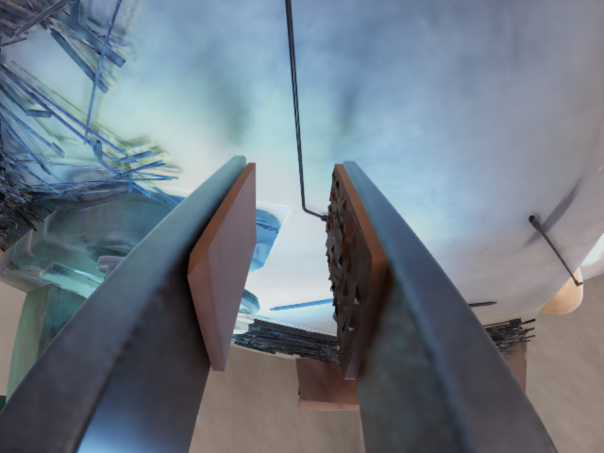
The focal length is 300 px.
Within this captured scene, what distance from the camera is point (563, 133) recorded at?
0.07m

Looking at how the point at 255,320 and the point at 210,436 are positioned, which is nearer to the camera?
the point at 255,320

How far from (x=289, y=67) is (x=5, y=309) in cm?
103.5

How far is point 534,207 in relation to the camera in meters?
0.11

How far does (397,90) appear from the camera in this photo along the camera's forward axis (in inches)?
2.71

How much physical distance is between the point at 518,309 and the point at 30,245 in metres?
0.42

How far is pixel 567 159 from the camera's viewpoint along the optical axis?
0.262 feet

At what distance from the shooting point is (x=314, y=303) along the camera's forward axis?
221 millimetres

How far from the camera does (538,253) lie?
146 millimetres

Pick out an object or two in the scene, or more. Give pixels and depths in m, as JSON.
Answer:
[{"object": "thin dark wire", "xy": [288, 8], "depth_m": 0.050}]

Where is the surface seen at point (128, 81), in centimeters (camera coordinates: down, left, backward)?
(-3.9, 4.7, -6.6)

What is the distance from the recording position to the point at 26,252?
116mm

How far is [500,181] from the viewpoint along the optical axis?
9.5 centimetres

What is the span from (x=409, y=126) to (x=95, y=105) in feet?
0.31

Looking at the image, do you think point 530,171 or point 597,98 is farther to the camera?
point 530,171

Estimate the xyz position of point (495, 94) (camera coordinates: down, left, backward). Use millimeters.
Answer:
(-36, -53, -65)

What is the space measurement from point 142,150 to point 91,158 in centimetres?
2.5

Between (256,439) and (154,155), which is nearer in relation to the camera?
(154,155)
